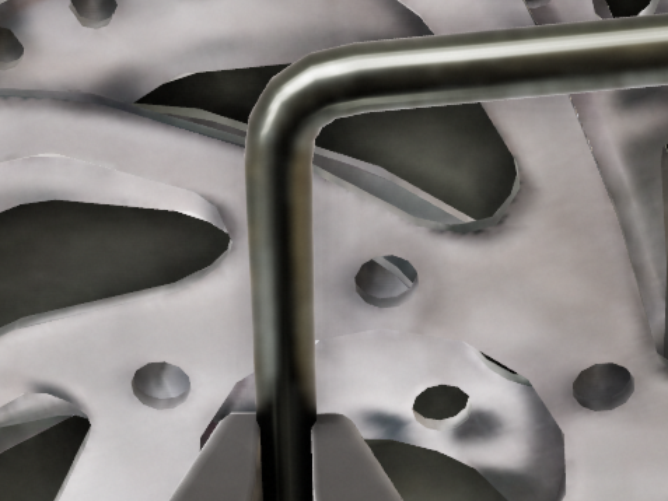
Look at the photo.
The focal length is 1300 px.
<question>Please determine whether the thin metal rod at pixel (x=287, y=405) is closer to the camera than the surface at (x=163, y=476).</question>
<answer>Yes</answer>
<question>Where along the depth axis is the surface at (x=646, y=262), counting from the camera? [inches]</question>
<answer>4.8 inches</answer>
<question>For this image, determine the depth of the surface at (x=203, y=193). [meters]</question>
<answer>0.115 meters</answer>
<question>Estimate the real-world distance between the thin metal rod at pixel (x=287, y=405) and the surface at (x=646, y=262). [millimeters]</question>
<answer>38 millimeters</answer>
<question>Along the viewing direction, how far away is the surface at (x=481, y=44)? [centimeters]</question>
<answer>9.0 centimeters</answer>
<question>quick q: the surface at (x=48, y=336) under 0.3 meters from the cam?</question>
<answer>Yes</answer>
